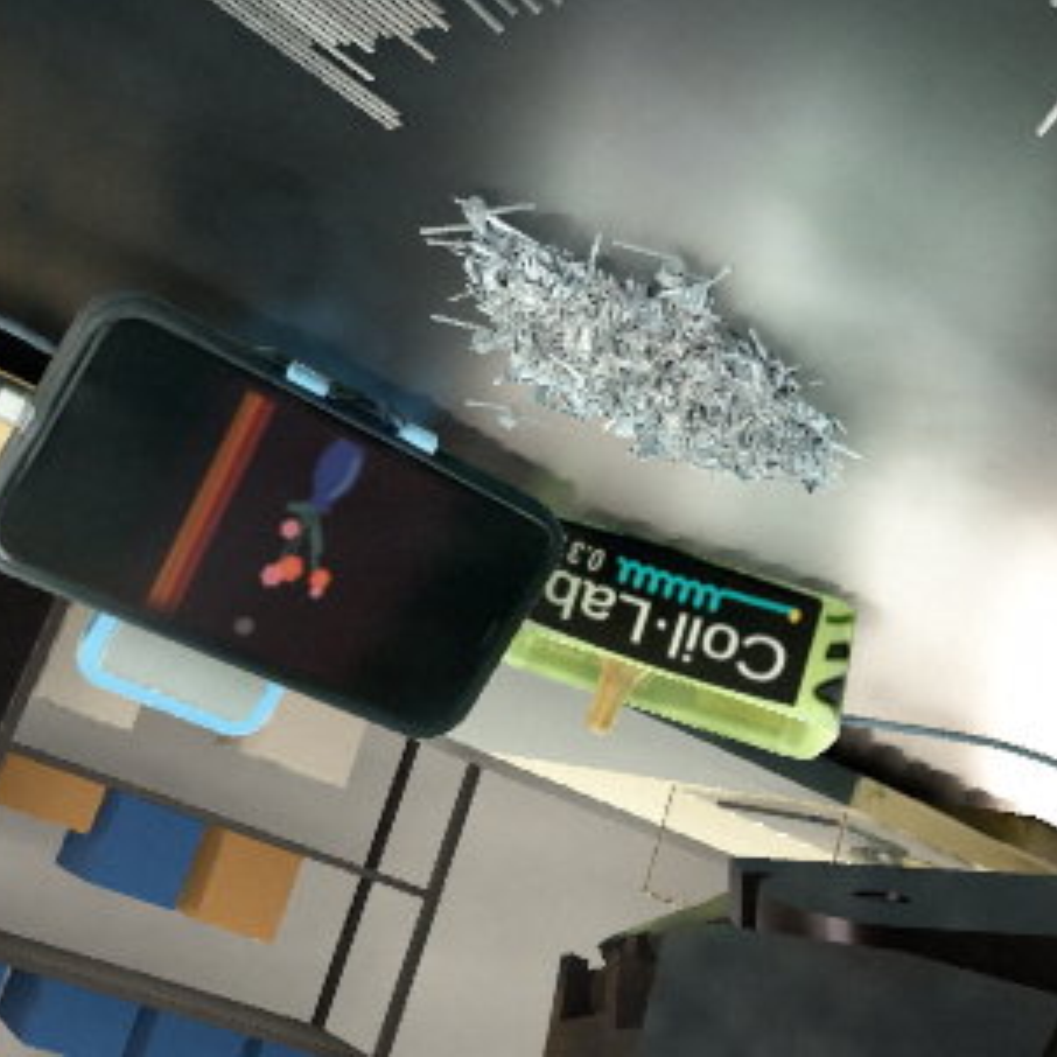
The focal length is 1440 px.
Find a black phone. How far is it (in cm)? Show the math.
Location: (446, 561)
Opposite edges: (127, 622), (262, 353)
Size in the image = √((262 − 127)² + (622 − 353)²) = 301 px
True size ≈ 7.7 cm
Distance from the camera = focal length × true size ÷ size in the image = 1440 × 7.7 ÷ 301 = 36.8 cm
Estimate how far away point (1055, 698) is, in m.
0.45
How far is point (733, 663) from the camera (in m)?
0.41
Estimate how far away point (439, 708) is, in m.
0.41
